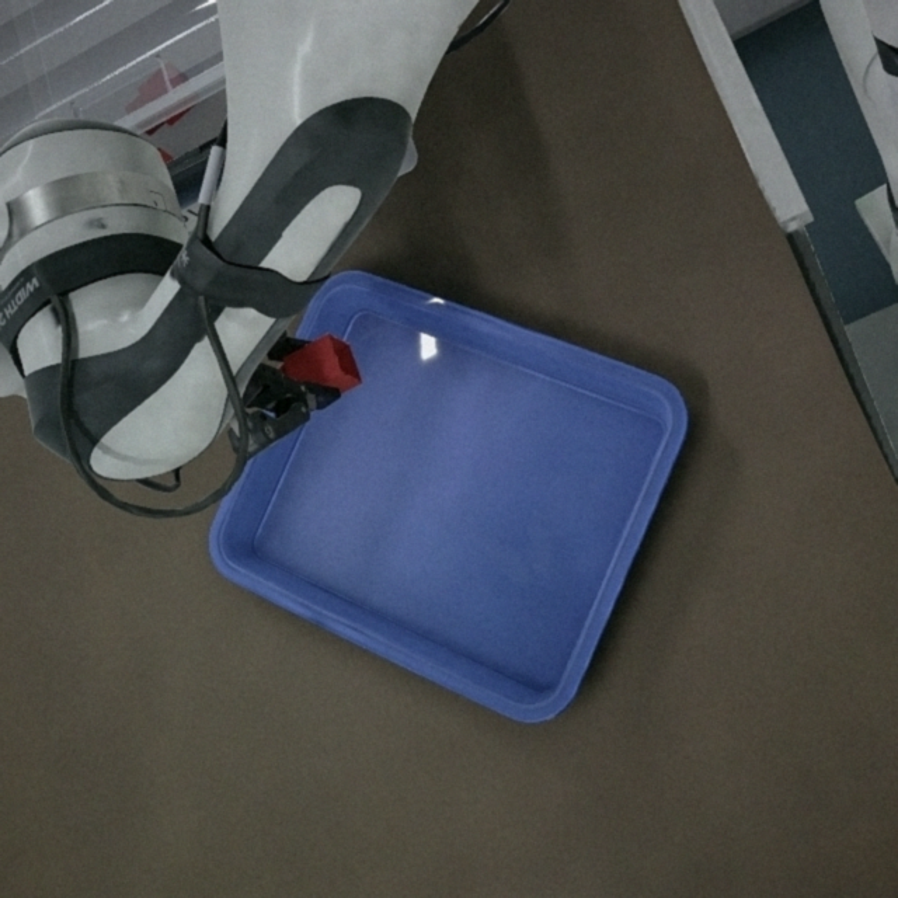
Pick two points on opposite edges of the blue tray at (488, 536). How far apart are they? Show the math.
True size ≈ 26.8 cm
Opposite edges: (376, 652), (516, 324)
Apparent size = √((516 - 376)² + (652 - 324)²) = 357 px
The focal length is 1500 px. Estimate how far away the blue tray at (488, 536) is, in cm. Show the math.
Distance = focal length × true size / apparent size = 1500 × 26.8 / 357 = 112.6 cm
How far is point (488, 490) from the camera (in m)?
1.147
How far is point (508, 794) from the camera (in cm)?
109.6
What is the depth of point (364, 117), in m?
0.594
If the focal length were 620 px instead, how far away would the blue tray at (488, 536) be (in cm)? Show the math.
Distance = focal length × true size / apparent size = 620 × 26.8 / 357 = 46.5 cm
